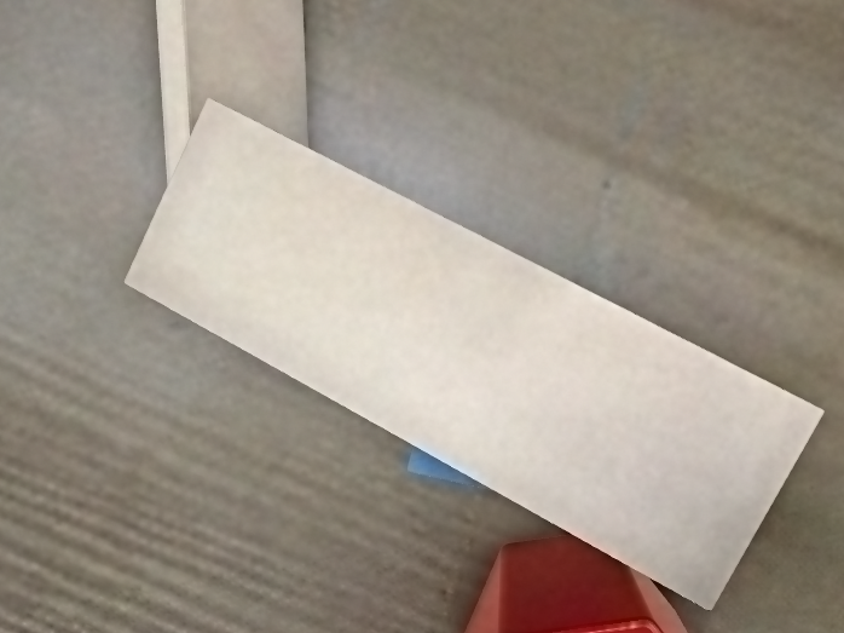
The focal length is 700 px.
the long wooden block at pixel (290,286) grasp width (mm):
28
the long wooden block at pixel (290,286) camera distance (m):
0.096
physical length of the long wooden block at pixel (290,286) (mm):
91
